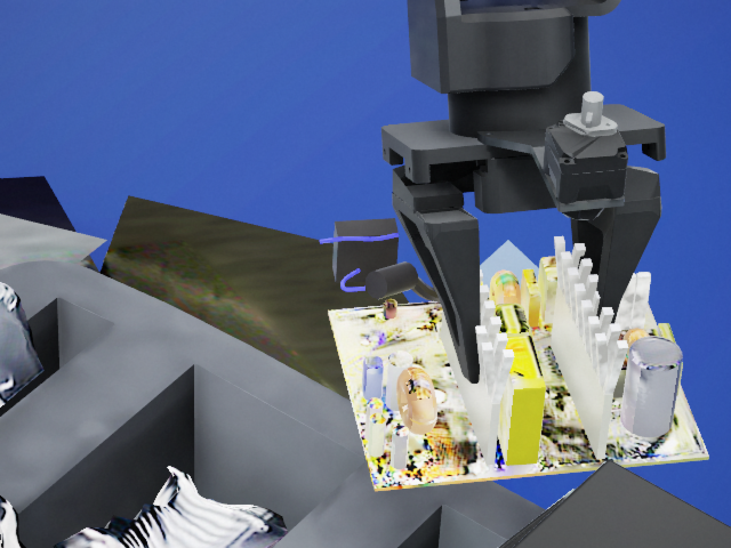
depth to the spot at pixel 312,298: 241.3 cm
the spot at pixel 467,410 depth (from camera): 116.1 cm
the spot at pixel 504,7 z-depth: 109.8 cm
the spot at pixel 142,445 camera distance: 127.1 cm
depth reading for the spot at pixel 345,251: 119.8 cm
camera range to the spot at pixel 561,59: 108.7 cm
